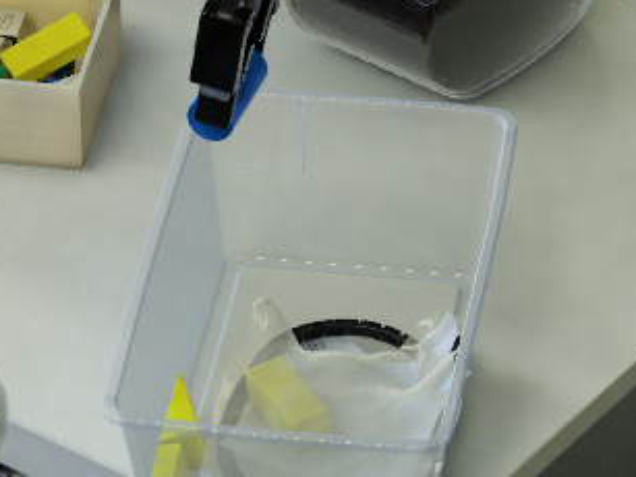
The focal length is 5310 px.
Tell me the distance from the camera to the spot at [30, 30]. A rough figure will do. About 345 centimeters.
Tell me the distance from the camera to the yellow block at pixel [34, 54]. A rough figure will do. About 339 centimeters.
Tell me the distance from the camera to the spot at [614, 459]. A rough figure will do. About 322 centimeters.
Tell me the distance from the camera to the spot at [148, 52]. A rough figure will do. About 346 centimeters.
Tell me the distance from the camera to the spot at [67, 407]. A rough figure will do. About 316 centimeters.
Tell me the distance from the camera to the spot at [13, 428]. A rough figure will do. About 316 centimeters.
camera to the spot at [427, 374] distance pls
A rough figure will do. About 313 centimeters.
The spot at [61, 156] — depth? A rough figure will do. About 335 centimeters.
